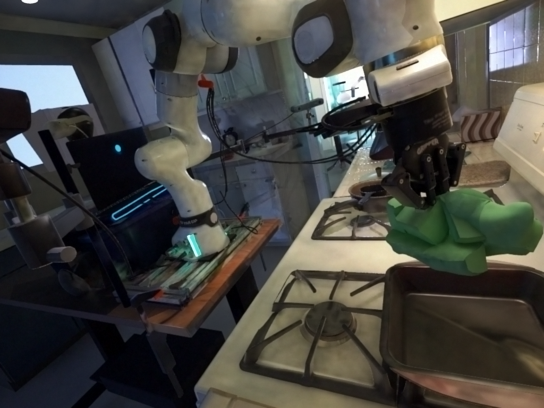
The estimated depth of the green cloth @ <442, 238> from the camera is 37.4 cm.
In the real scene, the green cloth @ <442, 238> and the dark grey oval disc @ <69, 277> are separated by 106.8 cm, point to point.
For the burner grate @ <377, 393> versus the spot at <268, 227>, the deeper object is the spot at <268, 227>.
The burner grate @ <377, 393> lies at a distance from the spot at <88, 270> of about 96.9 cm.
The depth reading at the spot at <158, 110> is 76.8 cm.
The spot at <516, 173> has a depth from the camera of 75.0 cm.
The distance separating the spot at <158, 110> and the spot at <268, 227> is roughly 58.1 cm.
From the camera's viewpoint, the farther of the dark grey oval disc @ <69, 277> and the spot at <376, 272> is the dark grey oval disc @ <69, 277>.
